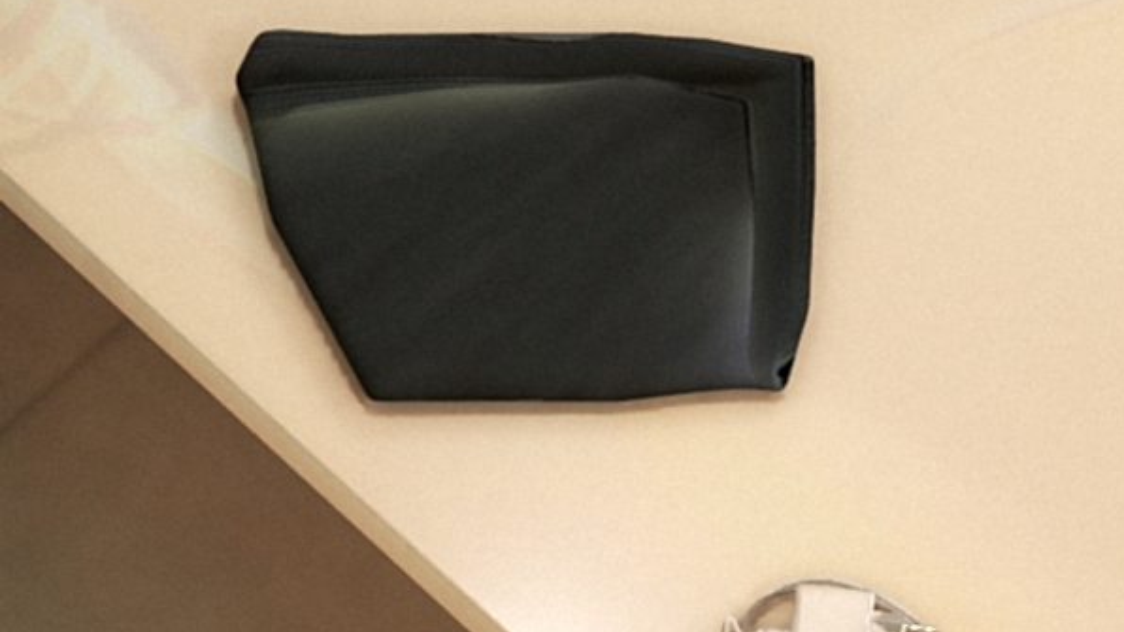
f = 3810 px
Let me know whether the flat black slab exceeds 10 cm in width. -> yes
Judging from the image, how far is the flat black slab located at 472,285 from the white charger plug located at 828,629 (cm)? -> 26 cm
